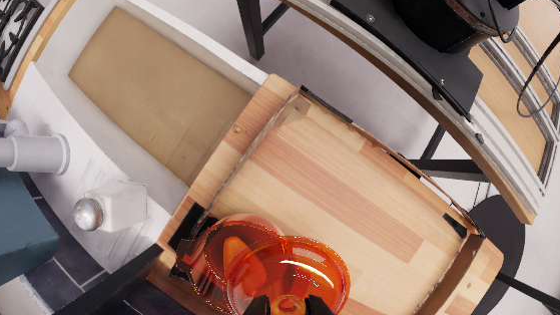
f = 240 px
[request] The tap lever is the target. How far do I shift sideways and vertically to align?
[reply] 290 mm left, 117 mm up
